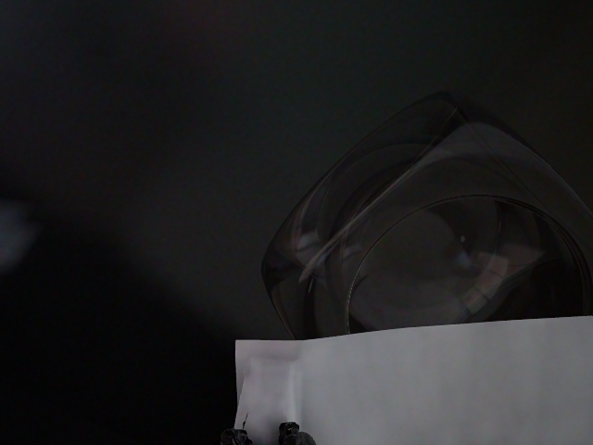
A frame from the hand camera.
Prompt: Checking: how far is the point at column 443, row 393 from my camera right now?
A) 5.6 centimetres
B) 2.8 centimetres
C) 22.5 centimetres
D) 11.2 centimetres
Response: D)

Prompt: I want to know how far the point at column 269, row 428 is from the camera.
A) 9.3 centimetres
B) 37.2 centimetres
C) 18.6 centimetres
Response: A)

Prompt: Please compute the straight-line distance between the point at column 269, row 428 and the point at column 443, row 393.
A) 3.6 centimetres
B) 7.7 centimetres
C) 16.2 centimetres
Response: A)

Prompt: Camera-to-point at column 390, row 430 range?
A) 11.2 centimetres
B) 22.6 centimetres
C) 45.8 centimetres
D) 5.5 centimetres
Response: A)

